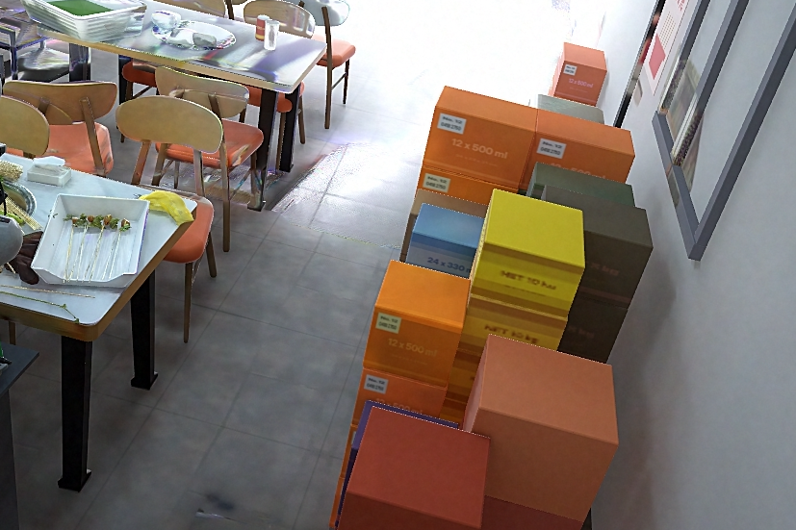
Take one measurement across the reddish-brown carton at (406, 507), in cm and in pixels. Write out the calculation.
Actual size ≈ 29.9 cm
Endpoints: (345, 491), (481, 527)
Size in pixels = sqrt((481 - 345)^2 + (527 - 491)^2) = 141 px
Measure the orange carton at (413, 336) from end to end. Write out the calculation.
Actual size ≈ 30.9 cm
Endpoints: (403, 377), (431, 269)
Size in pixels = sqrt((431 - 403)^2 + (377 - 269)^2) = 112 px
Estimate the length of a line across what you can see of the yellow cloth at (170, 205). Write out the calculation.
Actual size ≈ 15.8 cm
Endpoints: (150, 193), (194, 220)
Size in pixels = sqrt((194 - 150)^2 + (220 - 193)^2) = 52 px
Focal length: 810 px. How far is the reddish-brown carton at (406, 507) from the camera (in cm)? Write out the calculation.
Depth = focal length * actual size / size in pixels = 810 * 29.9 / 141 = 171.8 cm
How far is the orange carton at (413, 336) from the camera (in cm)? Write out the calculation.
Depth = focal length * actual size / size in pixels = 810 * 30.9 / 112 = 223.5 cm
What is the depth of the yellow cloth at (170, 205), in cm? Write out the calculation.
Depth = focal length * actual size / size in pixels = 810 * 15.8 / 52 = 246.1 cm
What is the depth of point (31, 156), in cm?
291.3
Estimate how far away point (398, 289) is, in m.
2.173
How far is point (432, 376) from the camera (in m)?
2.170
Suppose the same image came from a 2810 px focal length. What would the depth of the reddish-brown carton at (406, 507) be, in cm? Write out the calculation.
Depth = focal length * actual size / size in pixels = 2810 * 29.9 / 141 = 595.9 cm
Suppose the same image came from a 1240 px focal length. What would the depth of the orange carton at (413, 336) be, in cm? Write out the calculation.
Depth = focal length * actual size / size in pixels = 1240 * 30.9 / 112 = 342.1 cm
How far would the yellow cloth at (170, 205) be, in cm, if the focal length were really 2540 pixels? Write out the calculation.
Depth = focal length * actual size / size in pixels = 2540 * 15.8 / 52 = 771.8 cm
